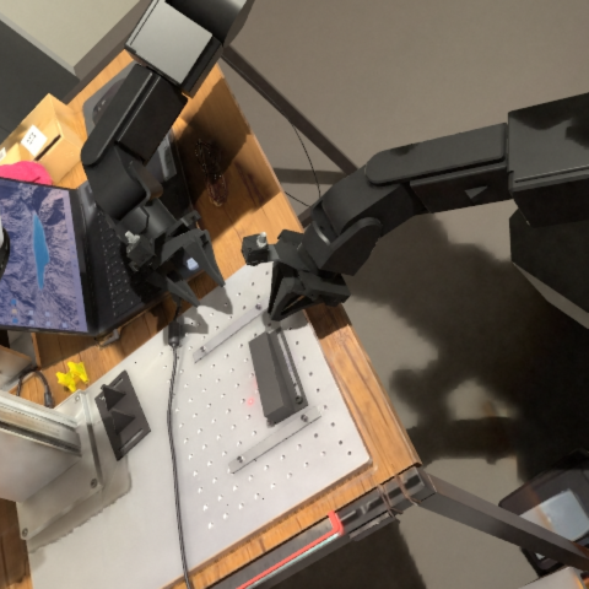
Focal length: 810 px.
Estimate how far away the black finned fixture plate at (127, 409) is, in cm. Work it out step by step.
Physical size ≈ 9.8 cm
Opposite edges: (109, 384), (134, 446)
Size in the image = √((134 − 109)² + (446 − 384)²) = 67 px
Depth = focal length × physical size ÷ size in the image = 810 × 9.8 ÷ 67 = 118.5 cm
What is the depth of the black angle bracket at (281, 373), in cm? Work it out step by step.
Physical size ≈ 5.2 cm
Opposite edges: (256, 382), (296, 369)
Size in the image = √((296 − 256)² + (382 − 369)²) = 42 px
Depth = focal length × physical size ÷ size in the image = 810 × 5.2 ÷ 42 = 100.3 cm
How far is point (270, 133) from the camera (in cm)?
234.7
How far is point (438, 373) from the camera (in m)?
1.744
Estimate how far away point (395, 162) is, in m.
0.871
